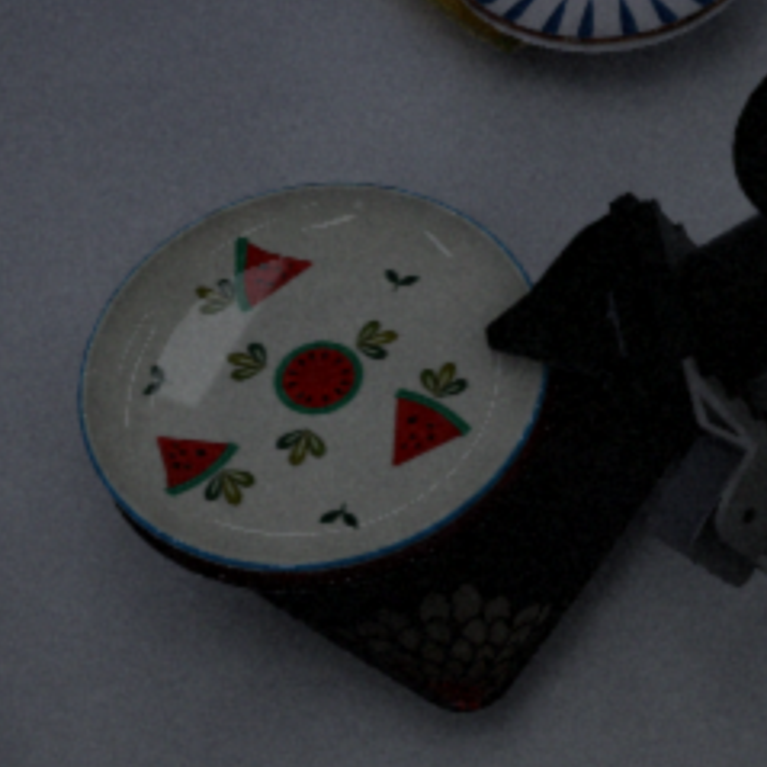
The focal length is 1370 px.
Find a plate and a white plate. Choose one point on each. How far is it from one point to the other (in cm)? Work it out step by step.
Plate: at (543, 425), depth ≈ 56.4 cm
White plate: at (223, 425), depth ≈ 58.9 cm
Offset across the image ≈ 13.7 cm
Depth offset = 58.9 - 56.4 = 2.5 cm
Total distance = √(offset across the image² + depth offset²) = √(13.7² + 2.5²) = 13.9 cm
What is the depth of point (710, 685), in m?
0.613
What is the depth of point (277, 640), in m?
0.638
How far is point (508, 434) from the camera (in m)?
0.572
